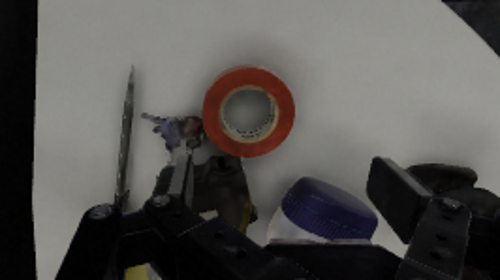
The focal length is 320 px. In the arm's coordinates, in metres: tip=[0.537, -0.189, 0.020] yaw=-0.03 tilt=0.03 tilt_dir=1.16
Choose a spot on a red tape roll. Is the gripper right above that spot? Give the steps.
Red tape roll: at (247, 143)
Spot straight below the gripper: (257, 113)
Offset right in the picture: about -0.010 m
Offset up in the picture: about -0.016 m
Picture right, in the arm's axes = (cos(yaw), sin(yaw)) = (cos(-0.03), sin(-0.03)) = (1.000, -0.030)
Picture up, in the arm's axes = (-sin(yaw), cos(yaw)) = (0.030, 1.000)
Move = offset right * picture right + offset up * picture up = -0.010 * (1.000, -0.030) + (-0.016) * (0.030, 1.000) = (-0.010, -0.016) m
Target = tip + move = (0.537, -0.189) + (-0.010, -0.016) = (0.527, -0.205) m
Distance to move = sqrt((-0.010)^2 + (-0.016)^2) = 0.019 m
Lined up (within 0.02 m)? 0.019 < 0.02, so yes
